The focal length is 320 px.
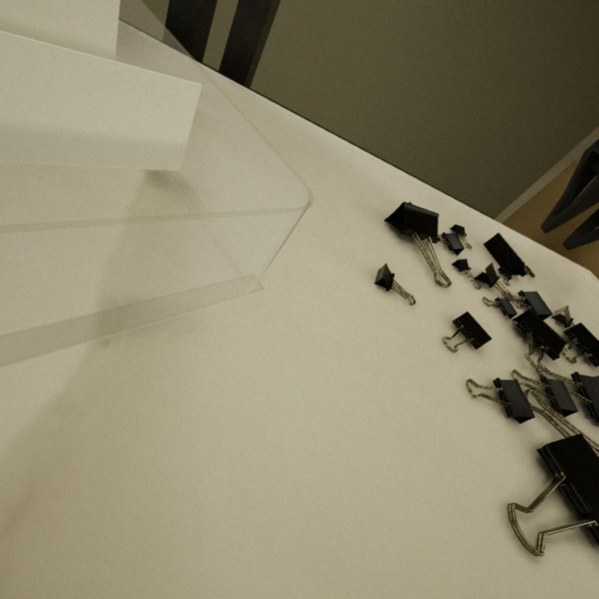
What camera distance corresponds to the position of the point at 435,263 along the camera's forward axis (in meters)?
0.28

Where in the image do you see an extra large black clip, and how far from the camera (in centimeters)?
[412,220], 28.4 centimeters

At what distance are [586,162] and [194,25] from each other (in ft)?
1.84

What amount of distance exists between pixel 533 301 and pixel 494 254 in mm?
83

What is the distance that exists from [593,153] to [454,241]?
5.21 inches

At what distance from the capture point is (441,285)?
10.41 inches

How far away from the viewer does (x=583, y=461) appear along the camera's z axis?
0.17 meters

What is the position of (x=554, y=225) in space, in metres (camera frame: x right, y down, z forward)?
(0.242, -0.070, 0.302)

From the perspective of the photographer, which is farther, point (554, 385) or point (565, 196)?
point (565, 196)

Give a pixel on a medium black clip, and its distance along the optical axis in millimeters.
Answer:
[476,341], 224 millimeters

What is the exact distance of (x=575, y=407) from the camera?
0.22 m

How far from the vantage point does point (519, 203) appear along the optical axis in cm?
83.7

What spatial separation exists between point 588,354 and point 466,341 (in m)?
0.20

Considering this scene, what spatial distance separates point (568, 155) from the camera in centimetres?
75.7

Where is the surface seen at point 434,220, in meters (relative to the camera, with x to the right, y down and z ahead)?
(0.128, -0.075, 0.301)

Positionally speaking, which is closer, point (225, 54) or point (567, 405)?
point (567, 405)

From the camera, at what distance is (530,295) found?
33.7 cm

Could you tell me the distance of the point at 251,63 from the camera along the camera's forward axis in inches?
20.45

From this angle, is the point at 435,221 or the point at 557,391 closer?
the point at 557,391
